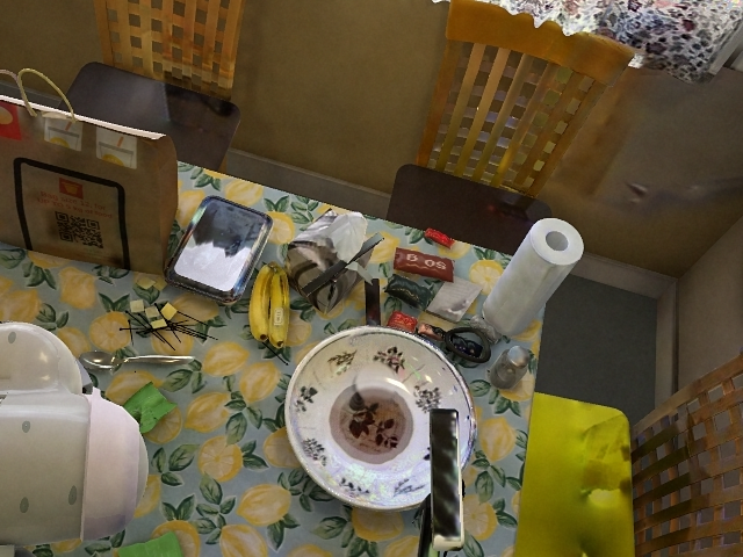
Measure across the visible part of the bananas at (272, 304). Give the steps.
Physical size: about 7.3 cm
Edge pixels: (249, 304), (289, 304)
Apparent size = 289 - 249 = 40 px
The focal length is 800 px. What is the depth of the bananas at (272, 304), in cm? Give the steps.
Depth = focal length * physical size / apparent size = 800 * 7.3 / 40 = 146.0 cm
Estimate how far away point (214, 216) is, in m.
1.551
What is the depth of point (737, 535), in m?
1.870
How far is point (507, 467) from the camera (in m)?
1.462
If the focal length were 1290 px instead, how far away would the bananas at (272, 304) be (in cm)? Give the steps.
Depth = focal length * physical size / apparent size = 1290 * 7.3 / 40 = 235.4 cm
